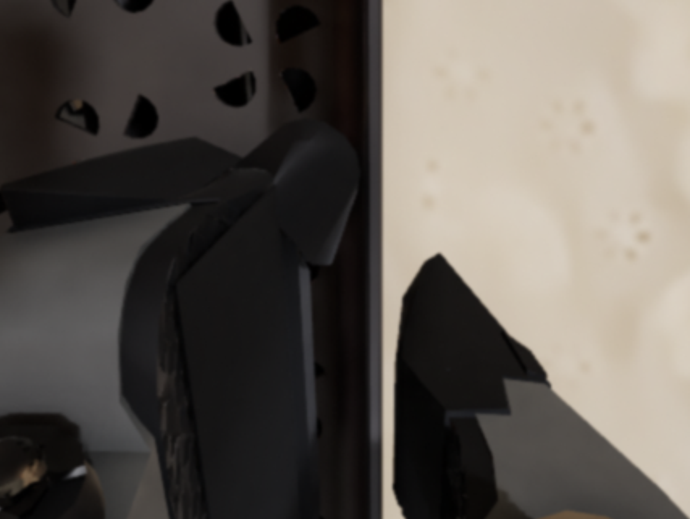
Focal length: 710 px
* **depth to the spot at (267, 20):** 96 millimeters
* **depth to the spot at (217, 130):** 101 millimeters
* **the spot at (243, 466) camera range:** 68 millimeters
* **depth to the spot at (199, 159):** 62 millimeters
